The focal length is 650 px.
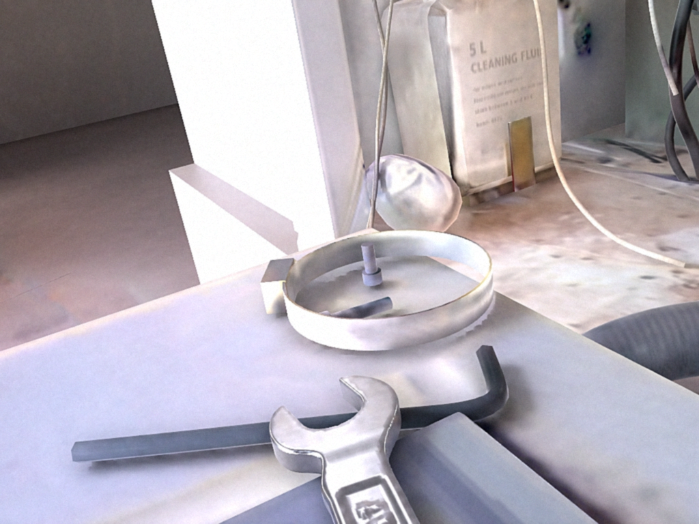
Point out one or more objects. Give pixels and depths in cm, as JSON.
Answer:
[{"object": "silver wrench", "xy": [352, 487], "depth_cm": 14.3}, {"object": "grey screw", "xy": [370, 273], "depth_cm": 26.5}, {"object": "hose clamp", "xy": [414, 330], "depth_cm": 21.5}, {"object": "long dark bar", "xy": [187, 441], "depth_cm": 18.2}]

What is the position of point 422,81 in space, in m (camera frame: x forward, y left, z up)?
(0.837, -0.094, 0.231)

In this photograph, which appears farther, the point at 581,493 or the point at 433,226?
the point at 433,226

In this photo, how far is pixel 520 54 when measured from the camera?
83.0cm

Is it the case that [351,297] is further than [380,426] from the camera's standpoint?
Yes

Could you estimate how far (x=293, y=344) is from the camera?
9.29 inches

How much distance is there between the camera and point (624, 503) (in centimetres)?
14.6

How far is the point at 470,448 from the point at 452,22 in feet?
2.317

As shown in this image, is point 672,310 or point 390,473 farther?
point 672,310

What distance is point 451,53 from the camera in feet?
2.583

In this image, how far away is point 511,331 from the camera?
220 millimetres

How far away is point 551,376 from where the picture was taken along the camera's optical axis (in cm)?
19.4

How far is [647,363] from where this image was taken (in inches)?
16.98

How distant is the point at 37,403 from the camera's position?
0.746ft

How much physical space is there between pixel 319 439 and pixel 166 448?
0.051 m

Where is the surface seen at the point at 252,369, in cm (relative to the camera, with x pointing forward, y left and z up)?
(22.5, 3.3, -3.7)

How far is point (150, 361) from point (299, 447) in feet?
0.346

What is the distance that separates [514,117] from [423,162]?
0.175 m
